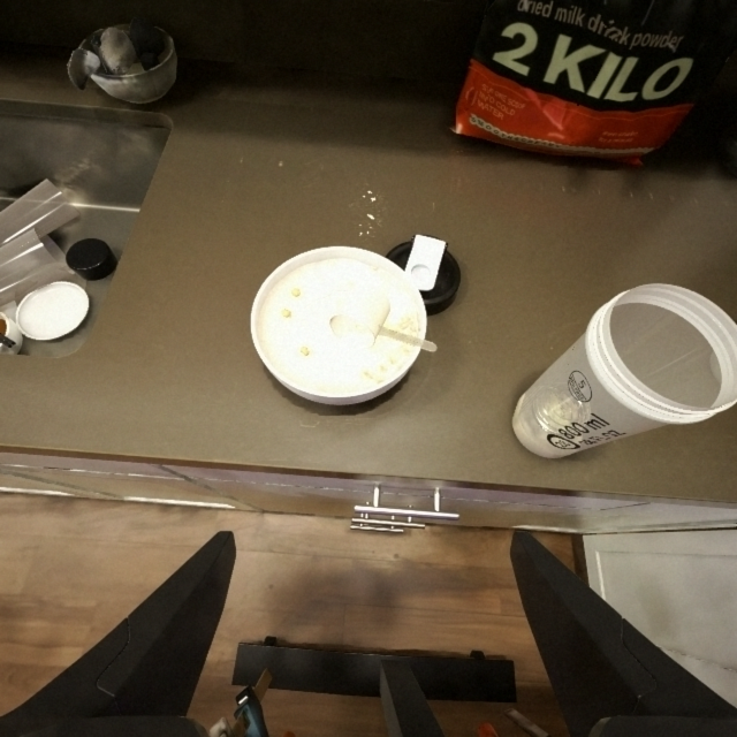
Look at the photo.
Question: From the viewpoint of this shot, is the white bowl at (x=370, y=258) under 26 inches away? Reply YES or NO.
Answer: YES

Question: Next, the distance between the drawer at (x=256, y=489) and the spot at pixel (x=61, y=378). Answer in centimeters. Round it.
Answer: 34 centimeters

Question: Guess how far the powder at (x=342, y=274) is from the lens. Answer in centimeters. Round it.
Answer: 42 centimeters

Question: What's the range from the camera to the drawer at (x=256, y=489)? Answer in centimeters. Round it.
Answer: 66 centimeters

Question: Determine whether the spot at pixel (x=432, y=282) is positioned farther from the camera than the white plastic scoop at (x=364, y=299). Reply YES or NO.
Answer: YES

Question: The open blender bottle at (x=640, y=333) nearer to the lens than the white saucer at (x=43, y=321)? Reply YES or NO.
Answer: YES

